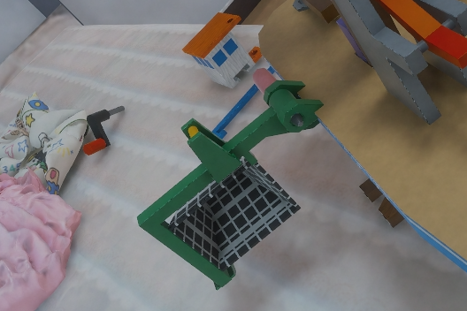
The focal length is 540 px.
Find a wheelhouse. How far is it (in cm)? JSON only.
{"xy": [219, 63], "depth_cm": 66.9}
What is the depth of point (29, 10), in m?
1.301
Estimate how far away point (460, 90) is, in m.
0.281
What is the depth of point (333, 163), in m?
0.500
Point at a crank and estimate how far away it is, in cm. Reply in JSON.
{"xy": [96, 120], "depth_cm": 76.1}
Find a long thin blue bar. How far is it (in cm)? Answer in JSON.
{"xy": [230, 117], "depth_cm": 64.0}
